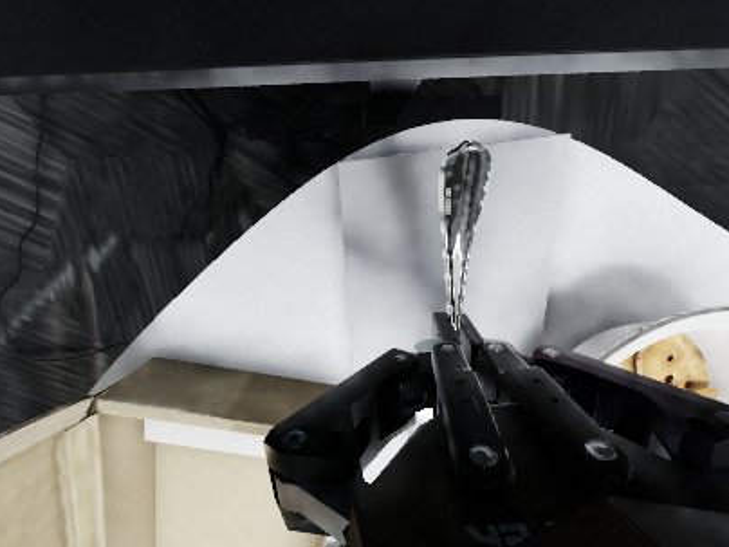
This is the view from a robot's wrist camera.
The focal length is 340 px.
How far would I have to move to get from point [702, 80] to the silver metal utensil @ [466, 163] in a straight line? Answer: 119.2 cm
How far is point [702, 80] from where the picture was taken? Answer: 82.6 cm
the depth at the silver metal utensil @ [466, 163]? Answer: 11.5 cm
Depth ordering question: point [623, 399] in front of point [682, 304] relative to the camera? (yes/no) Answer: yes
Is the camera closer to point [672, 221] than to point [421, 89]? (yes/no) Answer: yes
